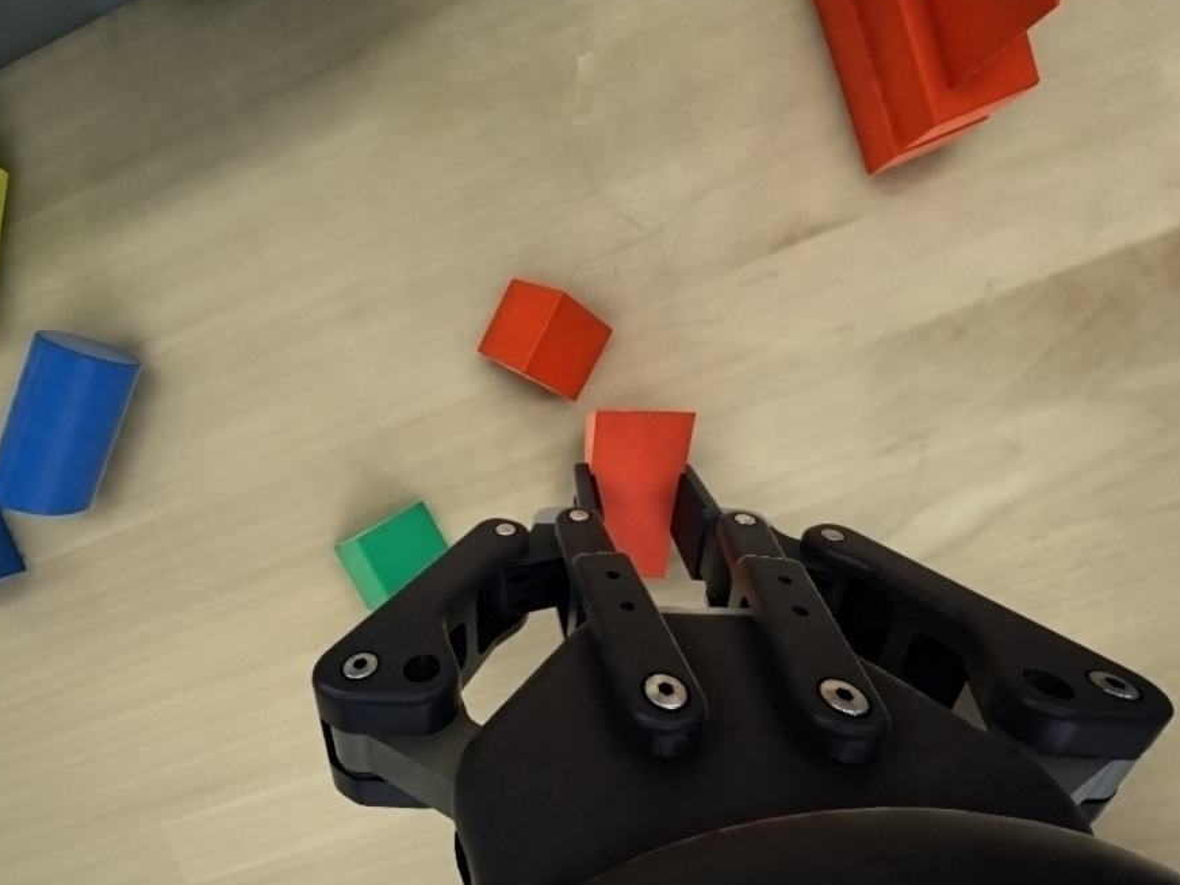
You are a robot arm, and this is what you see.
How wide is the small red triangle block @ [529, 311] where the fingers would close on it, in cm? Roughly 4cm.
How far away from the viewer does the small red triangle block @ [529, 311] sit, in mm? The small red triangle block @ [529, 311] sits about 165mm away.
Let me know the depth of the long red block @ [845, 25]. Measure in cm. I'd estimate 15cm.
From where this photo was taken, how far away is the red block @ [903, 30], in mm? Its depth is about 137mm.
